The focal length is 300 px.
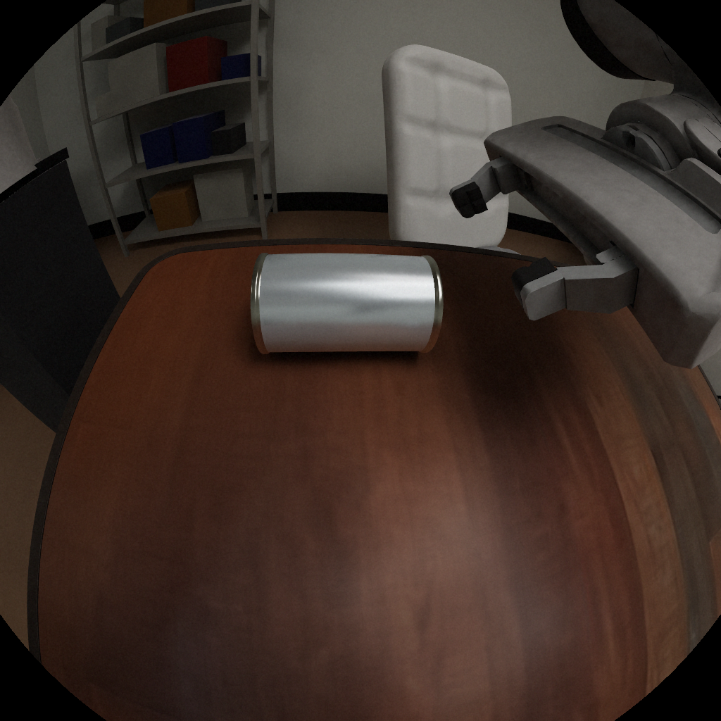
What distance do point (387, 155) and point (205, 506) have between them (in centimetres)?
93.3

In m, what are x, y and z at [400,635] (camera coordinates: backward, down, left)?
(-0.084, 0.108, -0.016)

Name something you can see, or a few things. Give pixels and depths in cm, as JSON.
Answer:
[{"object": "silver can", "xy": [355, 301], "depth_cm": 13.3}]

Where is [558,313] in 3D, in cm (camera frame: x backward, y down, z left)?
(-21.7, -4.0, -16.7)

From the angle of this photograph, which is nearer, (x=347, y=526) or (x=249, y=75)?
(x=347, y=526)

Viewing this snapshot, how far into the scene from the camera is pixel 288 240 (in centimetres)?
24.6

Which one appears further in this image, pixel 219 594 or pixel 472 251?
pixel 472 251

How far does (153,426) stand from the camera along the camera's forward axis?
0.131 metres

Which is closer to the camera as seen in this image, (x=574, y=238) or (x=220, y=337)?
(x=574, y=238)

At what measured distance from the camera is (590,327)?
21.3 cm

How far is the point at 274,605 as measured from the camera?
0.089m

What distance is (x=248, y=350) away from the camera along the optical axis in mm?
167

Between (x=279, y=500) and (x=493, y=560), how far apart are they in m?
0.098

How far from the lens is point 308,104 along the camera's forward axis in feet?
4.377

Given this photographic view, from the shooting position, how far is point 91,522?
0.092m

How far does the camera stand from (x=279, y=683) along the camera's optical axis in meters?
0.066

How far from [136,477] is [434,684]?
0.163m

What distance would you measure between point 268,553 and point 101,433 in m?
0.115
